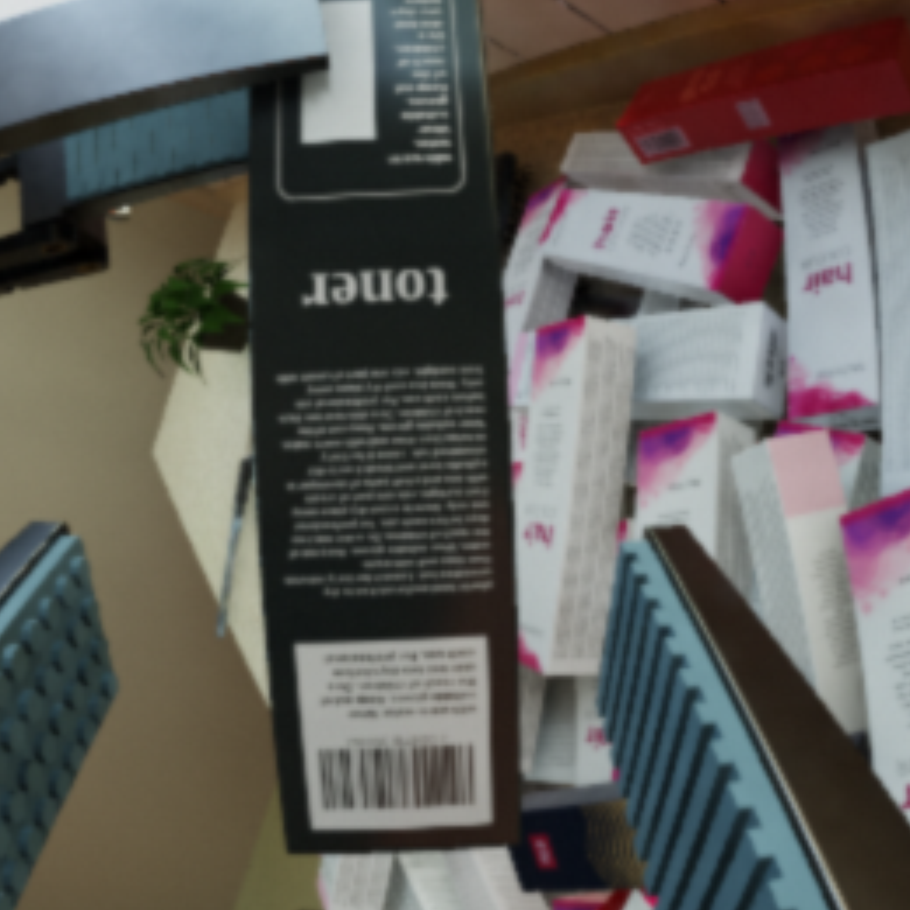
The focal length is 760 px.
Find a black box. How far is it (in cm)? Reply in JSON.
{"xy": [421, 474], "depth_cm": 11.6}
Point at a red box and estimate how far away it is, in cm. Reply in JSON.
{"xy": [820, 68], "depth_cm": 27.4}
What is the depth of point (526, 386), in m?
0.422
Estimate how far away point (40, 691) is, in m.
0.065
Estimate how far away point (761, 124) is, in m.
0.315
